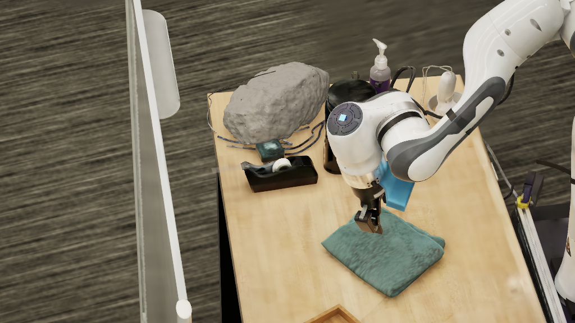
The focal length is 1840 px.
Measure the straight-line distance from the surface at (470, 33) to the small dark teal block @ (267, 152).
Measured point to point, the surface at (470, 33) and the small dark teal block @ (267, 152) are 0.82m apart.
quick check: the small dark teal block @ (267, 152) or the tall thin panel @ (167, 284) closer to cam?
Looking at the small dark teal block @ (267, 152) and the tall thin panel @ (167, 284), the camera sits closer to the tall thin panel.
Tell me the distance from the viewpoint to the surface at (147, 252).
The z-distance from the camera to the surface at (147, 252) is 4.16m.
